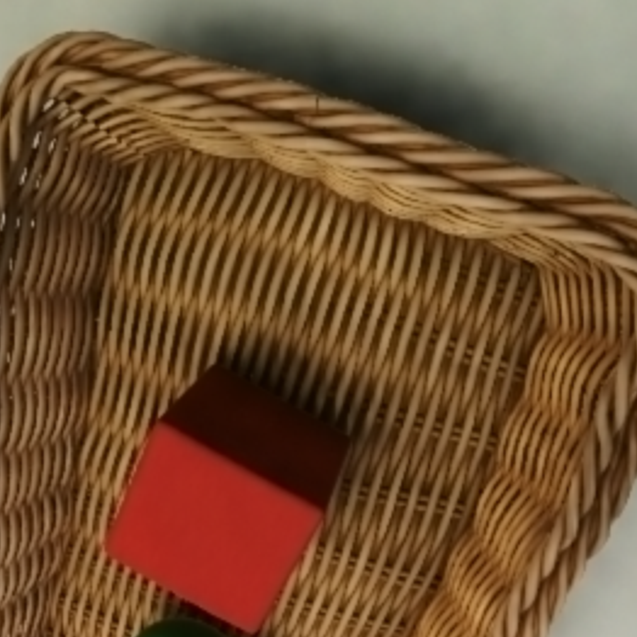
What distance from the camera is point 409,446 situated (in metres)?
0.253

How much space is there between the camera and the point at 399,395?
24.5 centimetres

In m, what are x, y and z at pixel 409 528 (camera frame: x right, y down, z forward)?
(0.029, 0.071, 0.261)

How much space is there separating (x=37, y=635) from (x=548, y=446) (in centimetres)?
22.3

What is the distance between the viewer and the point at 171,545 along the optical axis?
0.698ft

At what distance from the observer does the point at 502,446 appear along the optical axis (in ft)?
0.807

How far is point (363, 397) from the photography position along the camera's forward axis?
0.246 m

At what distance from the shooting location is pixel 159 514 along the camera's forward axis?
21.1 cm

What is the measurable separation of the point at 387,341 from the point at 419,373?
15 mm

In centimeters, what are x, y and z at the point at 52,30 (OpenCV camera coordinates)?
(-9.3, -9.6, 25.0)

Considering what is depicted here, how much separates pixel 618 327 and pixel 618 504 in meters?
0.046

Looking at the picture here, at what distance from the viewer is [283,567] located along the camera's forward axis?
207 millimetres

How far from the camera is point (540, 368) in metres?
0.230

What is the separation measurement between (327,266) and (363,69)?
61mm
